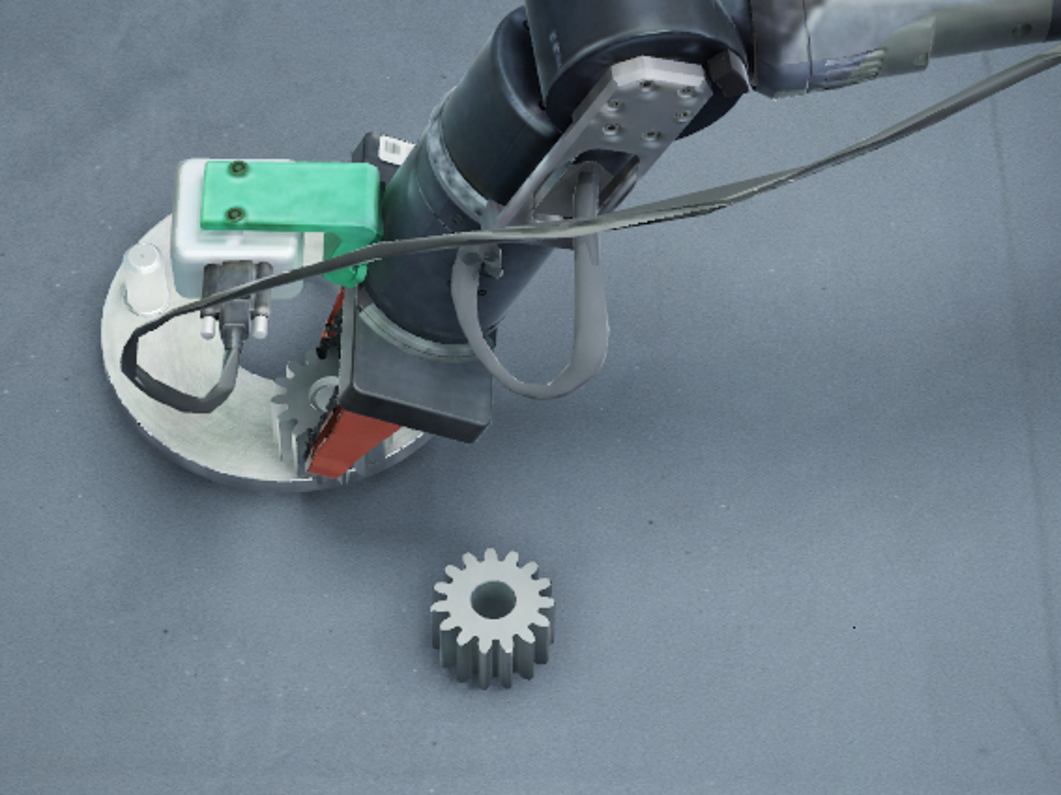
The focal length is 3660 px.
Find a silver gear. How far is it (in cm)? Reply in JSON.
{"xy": [511, 603], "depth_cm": 125.3}
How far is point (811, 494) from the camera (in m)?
1.30
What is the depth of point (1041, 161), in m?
1.39
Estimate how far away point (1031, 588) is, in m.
1.28
